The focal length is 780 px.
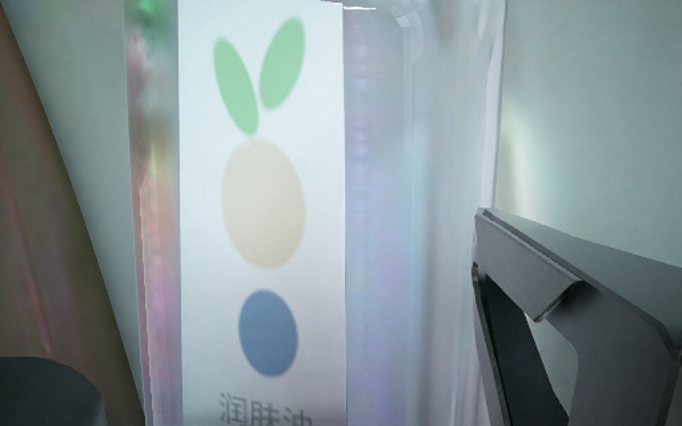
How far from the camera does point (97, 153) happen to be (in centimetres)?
22.8

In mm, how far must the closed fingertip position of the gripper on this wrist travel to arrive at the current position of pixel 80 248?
100

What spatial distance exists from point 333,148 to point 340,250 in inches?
0.71

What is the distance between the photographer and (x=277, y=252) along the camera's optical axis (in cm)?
13.8

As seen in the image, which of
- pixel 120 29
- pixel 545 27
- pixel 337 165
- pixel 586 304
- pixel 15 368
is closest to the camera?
pixel 15 368

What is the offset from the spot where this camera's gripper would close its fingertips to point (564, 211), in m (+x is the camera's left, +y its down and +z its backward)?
(-0.074, -0.008, -0.034)

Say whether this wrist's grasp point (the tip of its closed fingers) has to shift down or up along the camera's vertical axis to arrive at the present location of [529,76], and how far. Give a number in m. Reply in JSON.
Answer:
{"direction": "up", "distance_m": 0.038}

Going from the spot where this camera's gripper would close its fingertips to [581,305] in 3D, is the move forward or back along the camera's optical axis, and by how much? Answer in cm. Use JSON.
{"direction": "back", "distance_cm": 5.7}

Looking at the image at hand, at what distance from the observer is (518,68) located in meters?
0.178

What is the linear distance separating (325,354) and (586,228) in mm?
76

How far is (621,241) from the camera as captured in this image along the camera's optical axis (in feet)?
0.591

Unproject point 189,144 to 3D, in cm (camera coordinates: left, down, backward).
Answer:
(2.7, -1.2, -13.8)

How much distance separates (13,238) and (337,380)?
10.7 cm

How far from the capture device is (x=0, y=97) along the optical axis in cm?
21.2

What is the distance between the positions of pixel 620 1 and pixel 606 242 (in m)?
0.054

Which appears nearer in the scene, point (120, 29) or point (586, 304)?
point (586, 304)

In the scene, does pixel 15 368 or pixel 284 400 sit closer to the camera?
pixel 15 368

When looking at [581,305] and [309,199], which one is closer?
[581,305]

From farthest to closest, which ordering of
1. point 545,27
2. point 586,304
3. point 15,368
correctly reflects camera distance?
point 545,27 → point 586,304 → point 15,368

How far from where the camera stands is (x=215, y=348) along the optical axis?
0.487 feet

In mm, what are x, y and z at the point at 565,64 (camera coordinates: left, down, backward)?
(-50, -33, -174)

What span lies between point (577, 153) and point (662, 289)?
0.323 ft

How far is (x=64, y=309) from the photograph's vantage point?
21.8 cm

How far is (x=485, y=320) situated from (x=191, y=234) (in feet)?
0.181

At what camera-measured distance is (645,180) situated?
0.572ft

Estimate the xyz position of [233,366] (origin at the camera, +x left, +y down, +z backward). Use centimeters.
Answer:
(2.0, 2.9, -14.8)

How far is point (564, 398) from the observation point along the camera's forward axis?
196mm
